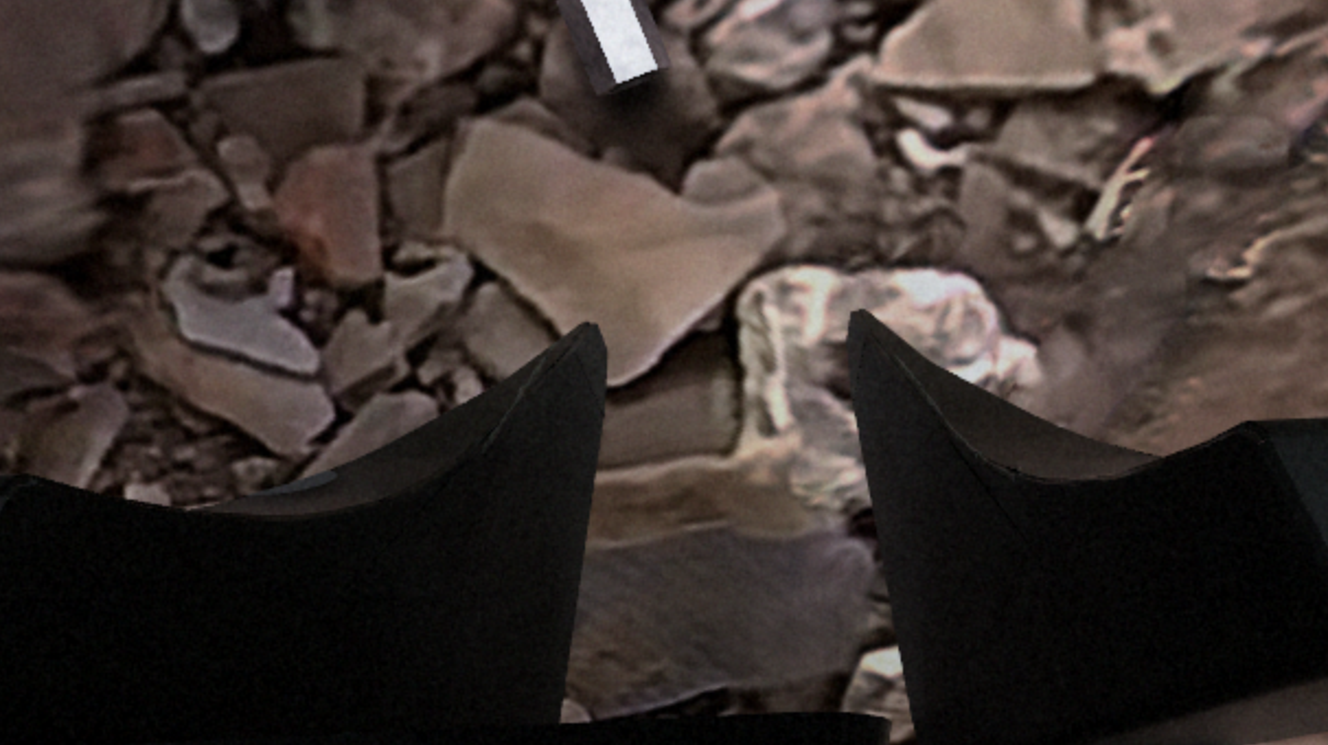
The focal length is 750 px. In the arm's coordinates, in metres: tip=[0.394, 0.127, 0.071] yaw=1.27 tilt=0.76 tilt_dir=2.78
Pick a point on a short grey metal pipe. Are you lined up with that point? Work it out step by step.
Short grey metal pipe: at (614, 3)
Going straight down, the gripper lands at: (718, 269)
Gap right in the picture ≈ -0.020 m
Gap up in the picture ≈ 0.062 m
Picture right, in the arm's axes = (cos(yaw), sin(yaw)) = (cos(1.27), sin(1.27)) = (0.296, 0.955)
Picture up, in the arm's axes = (-sin(yaw), cos(yaw)) = (-0.955, 0.296)
Move = gap right · picture right + gap up · picture up = -0.020 · (0.296, 0.955) + 0.062 · (-0.955, 0.296) = (-0.065, -0.001) m
New position = tip + move = (0.394, 0.127) + (-0.065, -0.001) = (0.329, 0.126) m
Distance to move = √((-0.065)² + (-0.001)²) = 0.065 m
Lined up (within 0.02 m)? 0.065 ≥ 0.02, so no
